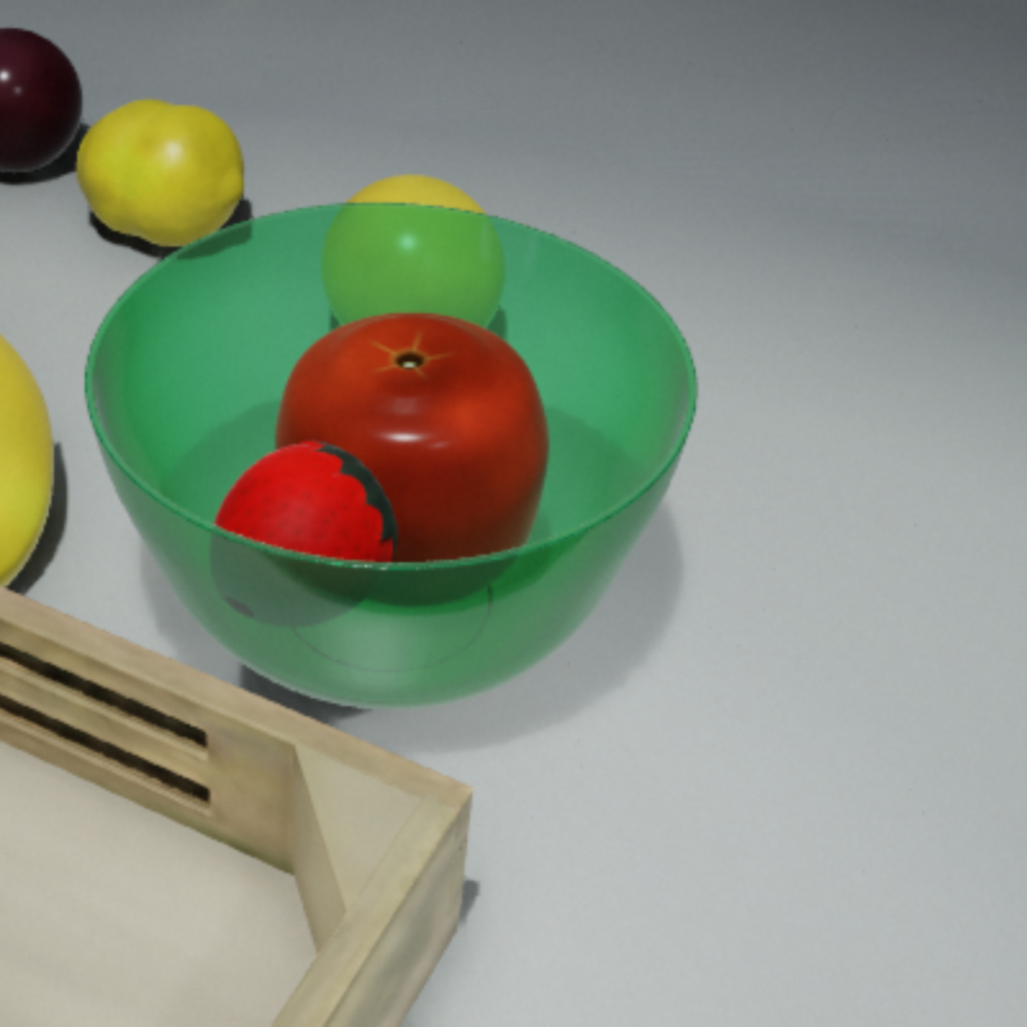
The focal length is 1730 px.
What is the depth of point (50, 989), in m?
0.381
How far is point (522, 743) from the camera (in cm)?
44.4
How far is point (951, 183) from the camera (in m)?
0.659
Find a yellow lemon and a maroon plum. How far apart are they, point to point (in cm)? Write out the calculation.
Yellow lemon: at (155, 181), depth ≈ 57.8 cm
Maroon plum: at (19, 96), depth ≈ 61.0 cm
Offset in the image plane ≈ 6.4 cm
Depth offset = 61.0 − 57.8 = 3.2 cm
Straight-line distance = √(offset in the image plane² + depth offset²) = √(6.4² + 3.2²) = 7.2 cm
